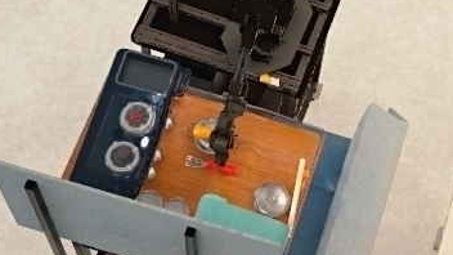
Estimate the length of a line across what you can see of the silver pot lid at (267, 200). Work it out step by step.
Physical span ≈ 9.6 cm
Edges: (252, 200), (290, 200)
Span in pixels = 290 - 252 = 38 px
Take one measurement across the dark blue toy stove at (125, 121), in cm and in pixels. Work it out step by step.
Physical span ≈ 18.4 cm
Edges: (94, 110), (162, 135)
Span in pixels = sqrt((162 - 94)^2 + (135 - 110)^2) = 72 px
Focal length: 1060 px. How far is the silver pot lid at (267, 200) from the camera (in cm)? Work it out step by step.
Distance from the camera = focal length * physical span / span in pixels = 1060 * 9.6 / 38 = 267.8 cm
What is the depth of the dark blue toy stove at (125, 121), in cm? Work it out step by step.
Distance from the camera = focal length * physical span / span in pixels = 1060 * 18.4 / 72 = 270.9 cm
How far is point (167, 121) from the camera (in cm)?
271.3
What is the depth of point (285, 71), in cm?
288.6
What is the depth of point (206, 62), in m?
2.841
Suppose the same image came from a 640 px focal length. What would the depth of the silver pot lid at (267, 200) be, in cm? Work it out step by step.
Distance from the camera = focal length * physical span / span in pixels = 640 * 9.6 / 38 = 161.7 cm
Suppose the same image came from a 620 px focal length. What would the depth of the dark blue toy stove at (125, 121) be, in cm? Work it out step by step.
Distance from the camera = focal length * physical span / span in pixels = 620 * 18.4 / 72 = 158.4 cm
